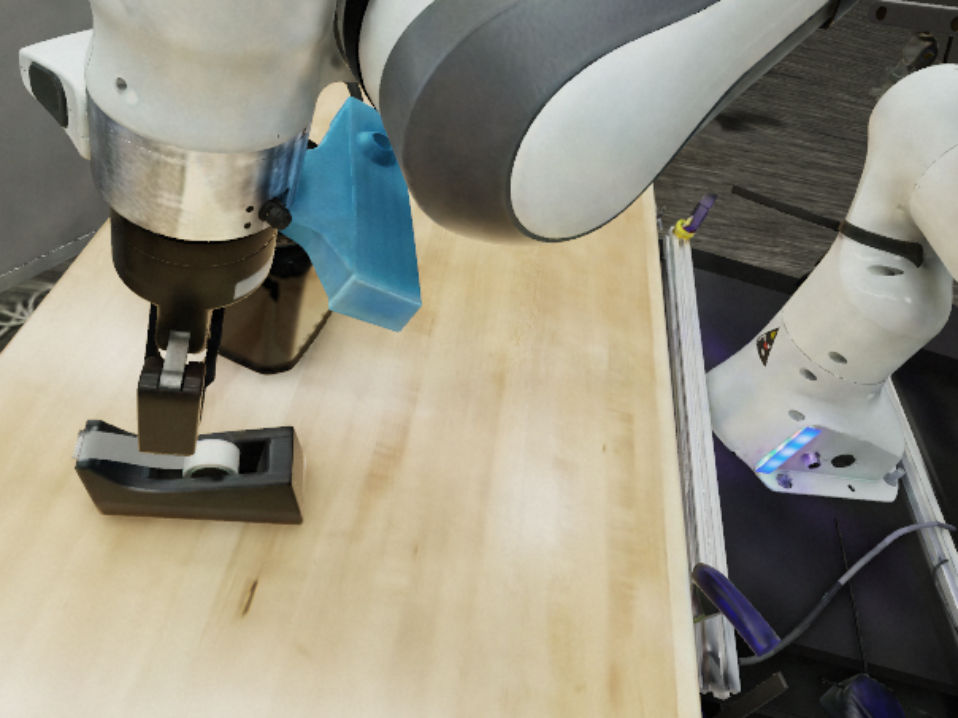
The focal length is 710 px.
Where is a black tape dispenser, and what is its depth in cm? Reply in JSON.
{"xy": [259, 458], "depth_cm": 54.0}
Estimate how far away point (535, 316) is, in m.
0.760
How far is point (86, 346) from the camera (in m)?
0.598
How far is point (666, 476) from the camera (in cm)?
66.0
